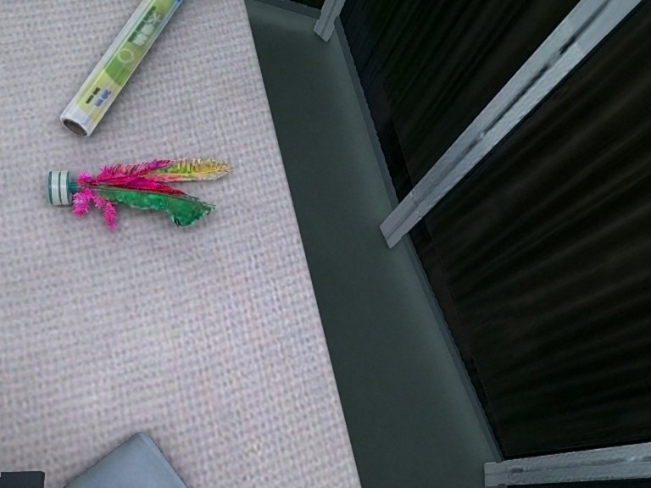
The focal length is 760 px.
Along the camera's viewing axis, the colourful feather shuttlecock at pixel (104, 183) is 0.846 meters out.
distance from the colourful feather shuttlecock at pixel (104, 183) to the surface at (607, 171) is roughly 0.662 meters
A straight line from the surface at (631, 230) to the surface at (4, 428) would be 0.811 meters long.
Looking at the surface at (37, 373) and the surface at (30, 37), the camera sits closer to the surface at (37, 373).
The estimated depth of the surface at (536, 46) from the camera is 1.093 meters.
The camera depth at the surface at (607, 171) is 1.036 meters.
In camera coordinates, the surface at (4, 428) has a depth of 0.770 meters.
